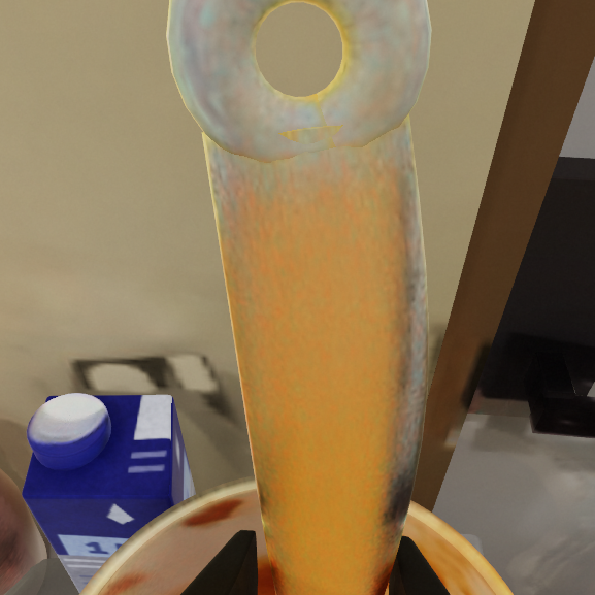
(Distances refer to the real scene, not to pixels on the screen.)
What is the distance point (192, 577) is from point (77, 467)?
2.87 inches

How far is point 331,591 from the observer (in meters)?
0.094

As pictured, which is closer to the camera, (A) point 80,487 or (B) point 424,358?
(B) point 424,358

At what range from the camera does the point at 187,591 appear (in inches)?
3.23

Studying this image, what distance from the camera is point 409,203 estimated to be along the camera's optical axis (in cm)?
5.9

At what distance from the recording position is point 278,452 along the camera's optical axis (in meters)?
0.078

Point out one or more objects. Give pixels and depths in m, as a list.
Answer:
- orange spatula (320, 178): 0.056 m

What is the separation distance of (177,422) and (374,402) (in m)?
0.247

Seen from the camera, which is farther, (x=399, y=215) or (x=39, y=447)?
(x=39, y=447)

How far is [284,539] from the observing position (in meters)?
0.088

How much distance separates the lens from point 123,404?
29.3 cm

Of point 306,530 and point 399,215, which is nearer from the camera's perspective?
point 399,215

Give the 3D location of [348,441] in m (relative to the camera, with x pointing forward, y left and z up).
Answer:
(0.075, -0.006, -0.018)

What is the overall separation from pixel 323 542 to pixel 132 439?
0.690 ft

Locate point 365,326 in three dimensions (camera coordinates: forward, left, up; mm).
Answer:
(65, -7, -3)

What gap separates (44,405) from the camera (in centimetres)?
28.4

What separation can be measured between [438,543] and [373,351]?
0.660ft

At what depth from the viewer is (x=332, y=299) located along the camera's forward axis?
6.3 centimetres
